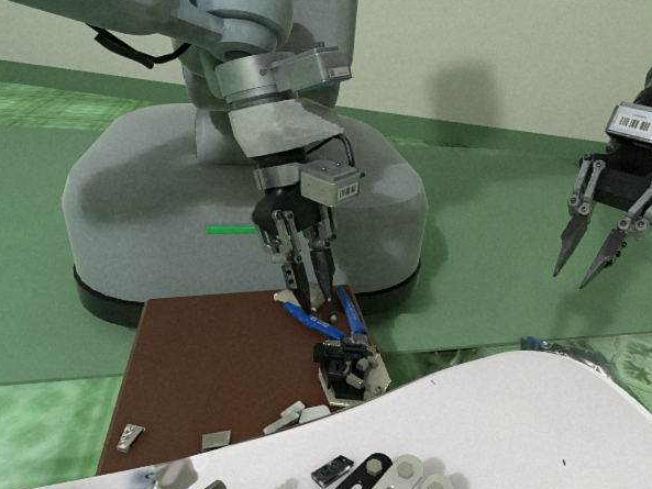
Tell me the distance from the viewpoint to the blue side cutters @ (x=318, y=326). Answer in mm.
531 millimetres
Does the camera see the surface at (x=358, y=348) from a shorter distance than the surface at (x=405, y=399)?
no
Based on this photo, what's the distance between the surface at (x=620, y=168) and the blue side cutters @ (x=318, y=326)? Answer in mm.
349 millimetres
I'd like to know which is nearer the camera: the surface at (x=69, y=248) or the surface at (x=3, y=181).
the surface at (x=69, y=248)
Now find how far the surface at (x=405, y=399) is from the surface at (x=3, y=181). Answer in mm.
1277 millimetres
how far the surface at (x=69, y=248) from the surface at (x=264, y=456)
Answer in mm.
849 millimetres
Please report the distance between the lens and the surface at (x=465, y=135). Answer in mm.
1943 millimetres
